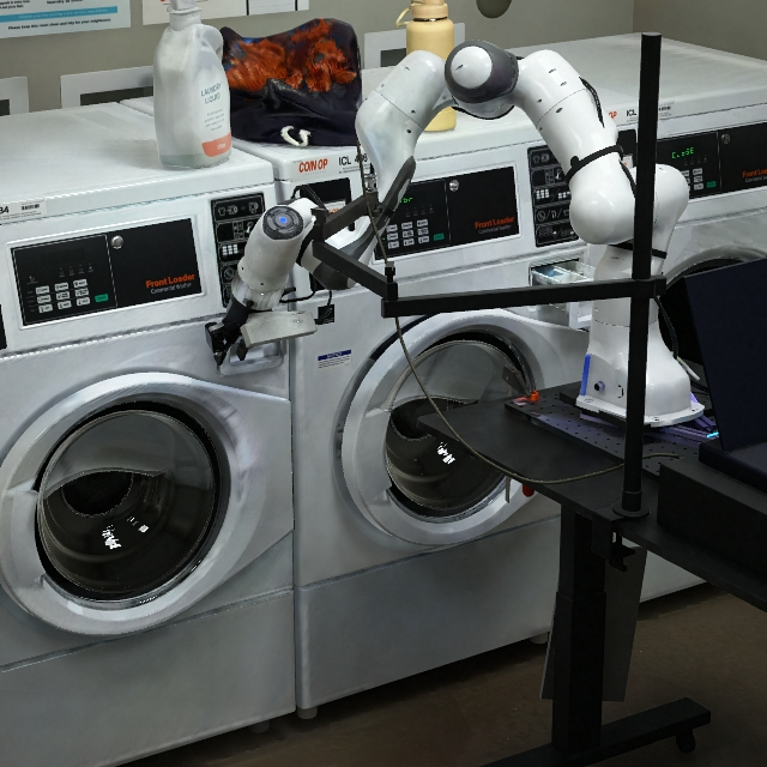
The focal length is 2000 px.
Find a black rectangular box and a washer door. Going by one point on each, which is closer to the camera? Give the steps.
Black rectangular box: pixel (718, 505), depth ≈ 283.6 cm
Washer door: pixel (148, 493), depth ≈ 366.8 cm
Compare the depths: 283.6 < 366.8
Closer: black rectangular box
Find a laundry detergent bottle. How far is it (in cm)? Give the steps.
Position in the image: (185, 48)
Opposite edges: (187, 8), (194, 167)
Apparent span = √((194 − 187)² + (167 − 8)²) = 159 px
Actual span ≈ 27.2 cm
Distance from the camera = focal length × actual span / apparent span = 2000 × 27.2 / 159 = 342.1 cm
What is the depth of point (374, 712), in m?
3.985
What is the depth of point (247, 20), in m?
4.329
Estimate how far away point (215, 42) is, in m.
3.504
